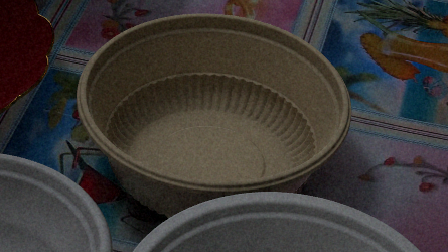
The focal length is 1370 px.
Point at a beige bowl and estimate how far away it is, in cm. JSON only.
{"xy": [251, 109], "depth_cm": 79.6}
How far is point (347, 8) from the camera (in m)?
0.89
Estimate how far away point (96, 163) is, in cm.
75.8
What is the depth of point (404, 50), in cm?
85.7
